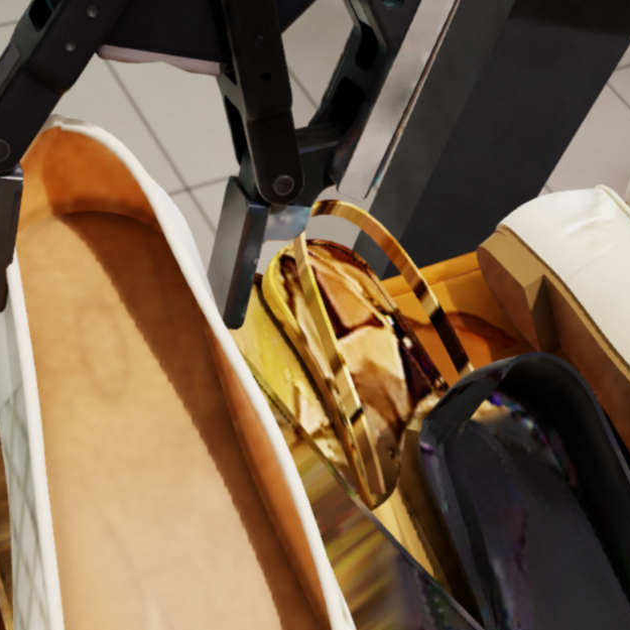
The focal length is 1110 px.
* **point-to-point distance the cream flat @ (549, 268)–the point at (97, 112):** 122 cm.
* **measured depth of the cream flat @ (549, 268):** 48 cm.
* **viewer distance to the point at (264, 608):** 29 cm.
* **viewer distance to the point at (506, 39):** 91 cm.
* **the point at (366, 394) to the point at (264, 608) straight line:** 18 cm.
